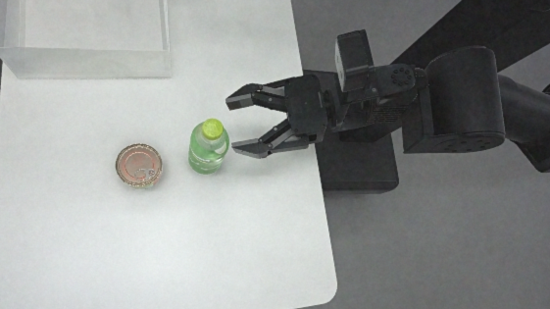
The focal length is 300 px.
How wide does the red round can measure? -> 7.6 centimetres
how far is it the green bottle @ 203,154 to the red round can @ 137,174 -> 13.3 centimetres
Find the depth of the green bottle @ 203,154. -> 45.7 centimetres
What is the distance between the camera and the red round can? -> 50.8 centimetres
